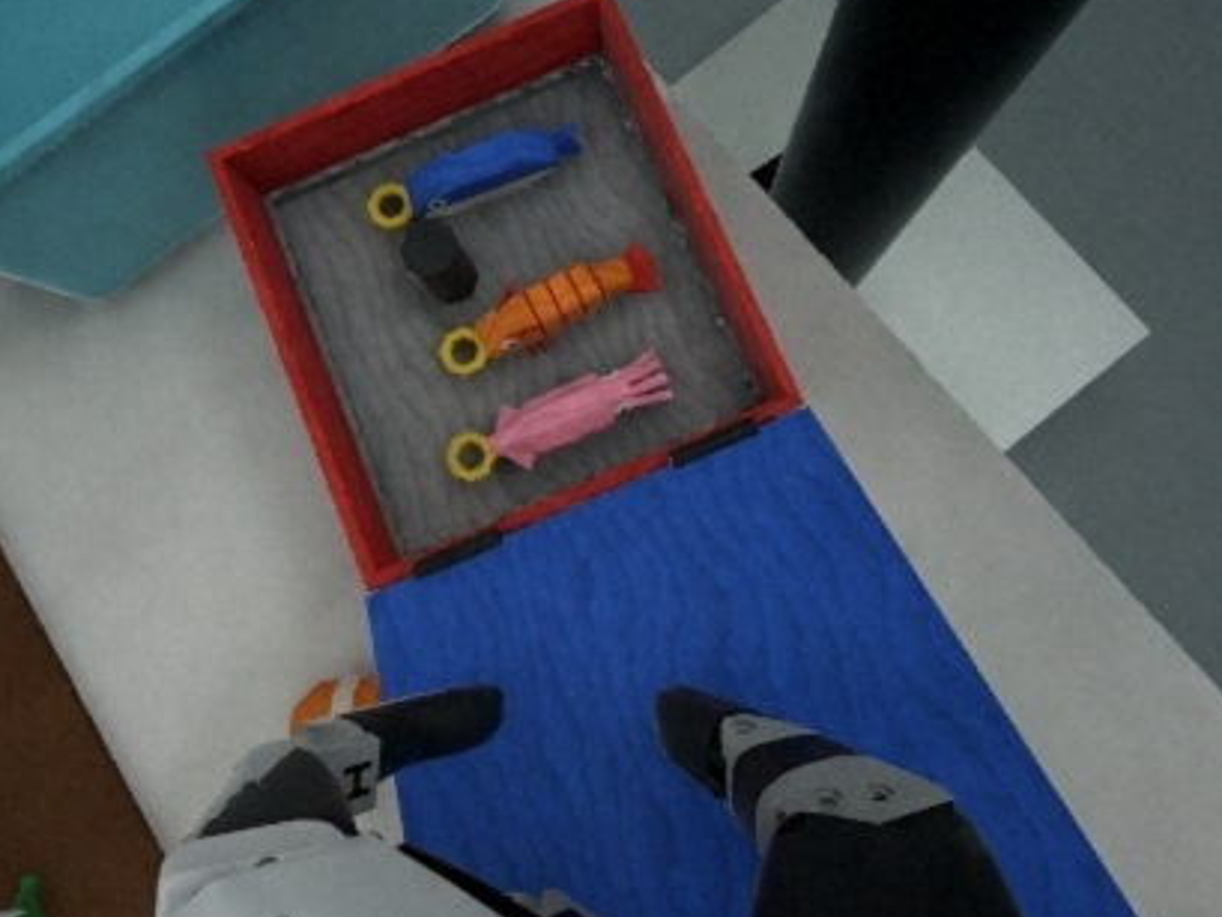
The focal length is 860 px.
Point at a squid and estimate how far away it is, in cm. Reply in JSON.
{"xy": [560, 410], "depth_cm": 25.2}
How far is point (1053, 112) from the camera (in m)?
1.088
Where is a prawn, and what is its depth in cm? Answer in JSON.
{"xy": [518, 318], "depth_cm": 25.6}
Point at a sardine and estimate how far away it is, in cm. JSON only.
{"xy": [428, 183], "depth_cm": 26.6}
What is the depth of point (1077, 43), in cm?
109.9
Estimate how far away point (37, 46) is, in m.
0.359
